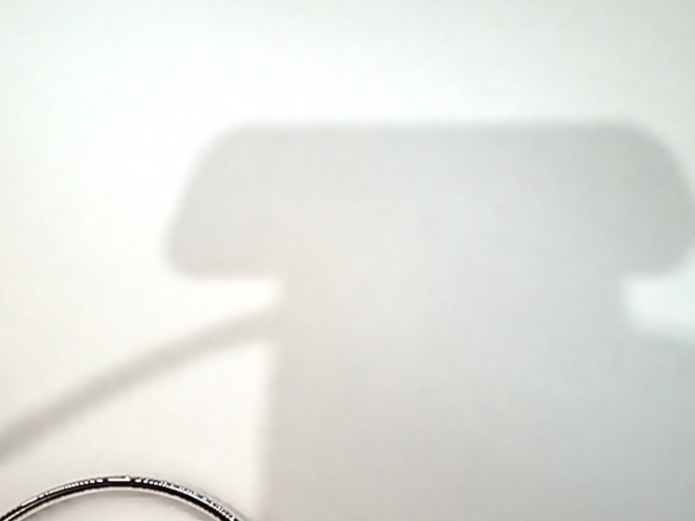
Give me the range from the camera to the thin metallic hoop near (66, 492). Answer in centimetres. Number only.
10

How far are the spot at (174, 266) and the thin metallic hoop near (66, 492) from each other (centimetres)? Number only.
4

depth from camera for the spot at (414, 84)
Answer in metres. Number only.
0.13

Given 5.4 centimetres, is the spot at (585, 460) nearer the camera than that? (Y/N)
N.

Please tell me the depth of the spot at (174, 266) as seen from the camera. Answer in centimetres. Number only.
12

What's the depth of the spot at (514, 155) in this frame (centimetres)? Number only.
13

